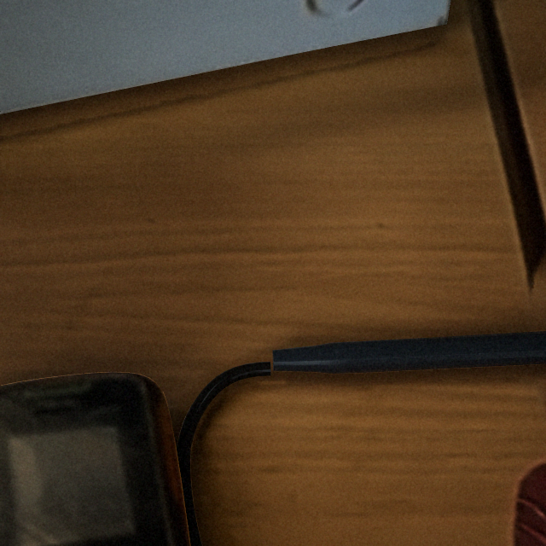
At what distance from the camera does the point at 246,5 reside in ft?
1.880

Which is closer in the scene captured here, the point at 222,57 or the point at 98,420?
the point at 98,420

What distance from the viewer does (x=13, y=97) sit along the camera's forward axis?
1.899 ft

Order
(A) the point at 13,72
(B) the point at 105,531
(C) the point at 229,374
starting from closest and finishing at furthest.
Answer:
(B) the point at 105,531
(C) the point at 229,374
(A) the point at 13,72

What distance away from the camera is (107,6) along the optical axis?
55.7cm

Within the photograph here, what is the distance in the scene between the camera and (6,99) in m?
0.579

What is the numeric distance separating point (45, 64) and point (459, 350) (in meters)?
0.161

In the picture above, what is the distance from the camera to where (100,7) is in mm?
557

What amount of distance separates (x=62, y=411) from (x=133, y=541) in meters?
0.045

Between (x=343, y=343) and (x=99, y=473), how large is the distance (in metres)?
0.082

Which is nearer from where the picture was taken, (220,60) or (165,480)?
(165,480)

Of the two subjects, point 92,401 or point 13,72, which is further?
point 13,72

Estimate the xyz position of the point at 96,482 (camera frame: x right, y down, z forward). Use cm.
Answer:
(-4.6, 5.4, 47.6)

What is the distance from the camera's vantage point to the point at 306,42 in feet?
1.950

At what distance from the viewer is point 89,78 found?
0.581 m

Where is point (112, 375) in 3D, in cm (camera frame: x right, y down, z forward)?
(-4.4, 2.8, 49.8)

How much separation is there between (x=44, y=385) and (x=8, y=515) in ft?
0.137

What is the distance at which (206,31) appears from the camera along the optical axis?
57.8 cm

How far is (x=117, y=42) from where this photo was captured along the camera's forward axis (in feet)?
1.873

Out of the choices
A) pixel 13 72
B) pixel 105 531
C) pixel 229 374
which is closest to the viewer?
pixel 105 531

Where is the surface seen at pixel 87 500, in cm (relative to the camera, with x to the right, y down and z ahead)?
(-4.8, 5.9, 47.3)

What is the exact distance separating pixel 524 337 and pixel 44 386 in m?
0.135
